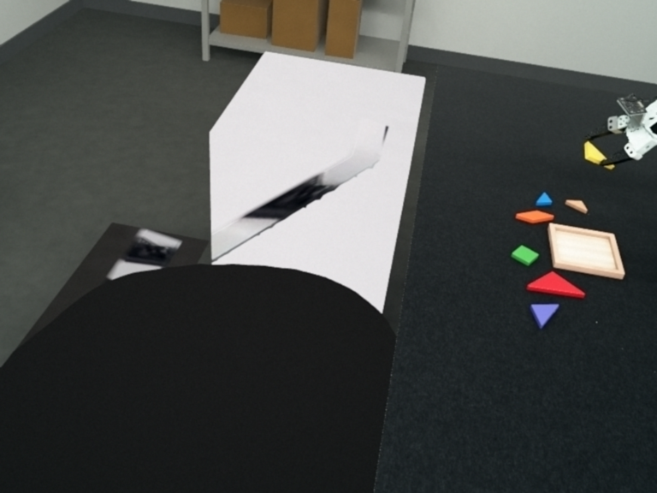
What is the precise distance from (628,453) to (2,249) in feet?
6.60

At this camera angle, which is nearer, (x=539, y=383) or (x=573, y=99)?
(x=539, y=383)

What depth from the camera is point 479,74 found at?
1882 mm

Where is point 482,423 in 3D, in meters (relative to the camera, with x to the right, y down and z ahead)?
(0.210, 0.242, 0.939)

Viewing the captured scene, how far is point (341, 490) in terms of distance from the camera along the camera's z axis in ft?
3.40

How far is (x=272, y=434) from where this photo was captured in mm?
1096

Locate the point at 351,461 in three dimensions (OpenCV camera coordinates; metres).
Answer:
(0.036, 0.339, 1.082)

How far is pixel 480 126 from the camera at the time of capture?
163.9 cm

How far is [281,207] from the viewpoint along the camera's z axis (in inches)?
70.80

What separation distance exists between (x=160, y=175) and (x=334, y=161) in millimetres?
1212

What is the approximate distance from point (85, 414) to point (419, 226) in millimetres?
666

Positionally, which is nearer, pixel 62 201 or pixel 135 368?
pixel 135 368

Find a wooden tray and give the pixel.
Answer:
[599,254]

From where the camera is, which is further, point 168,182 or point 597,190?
point 168,182

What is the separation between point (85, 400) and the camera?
111.5 cm

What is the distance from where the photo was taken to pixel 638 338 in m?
1.10

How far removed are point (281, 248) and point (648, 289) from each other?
0.97 metres

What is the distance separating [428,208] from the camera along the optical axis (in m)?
1.34
